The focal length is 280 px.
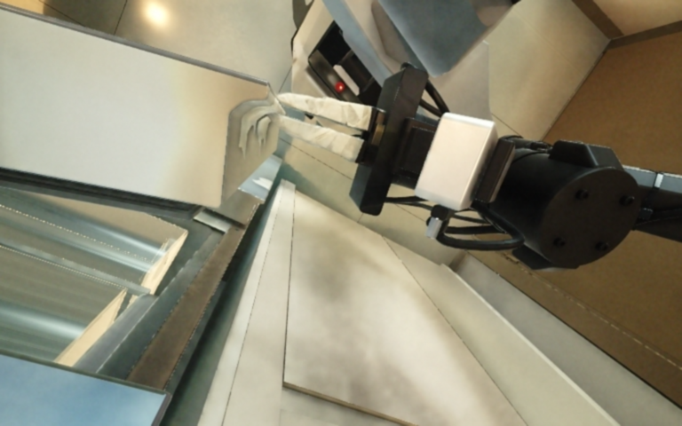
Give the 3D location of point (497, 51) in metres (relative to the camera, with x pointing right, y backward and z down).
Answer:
(0.702, -1.248, -0.722)

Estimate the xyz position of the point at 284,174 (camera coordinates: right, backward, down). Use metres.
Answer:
(-0.257, -1.268, -0.176)

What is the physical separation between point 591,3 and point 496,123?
585 millimetres

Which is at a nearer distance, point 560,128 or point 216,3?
point 216,3

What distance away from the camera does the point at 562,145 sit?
0.16 metres

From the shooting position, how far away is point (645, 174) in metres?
0.20

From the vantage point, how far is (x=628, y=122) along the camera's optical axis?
105.7 centimetres

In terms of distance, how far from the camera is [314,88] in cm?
93.1

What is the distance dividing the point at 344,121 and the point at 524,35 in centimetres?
151.4

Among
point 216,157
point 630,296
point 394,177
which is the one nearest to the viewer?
point 216,157

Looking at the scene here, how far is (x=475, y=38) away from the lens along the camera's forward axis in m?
0.31

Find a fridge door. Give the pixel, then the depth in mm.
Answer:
(110, 133), 109 mm

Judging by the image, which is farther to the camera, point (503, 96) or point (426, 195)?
point (503, 96)

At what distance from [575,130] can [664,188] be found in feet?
4.52

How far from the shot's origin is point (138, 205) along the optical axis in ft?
0.40

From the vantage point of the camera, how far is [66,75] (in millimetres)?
102

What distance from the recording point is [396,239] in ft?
4.75

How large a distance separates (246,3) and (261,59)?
0.19 m
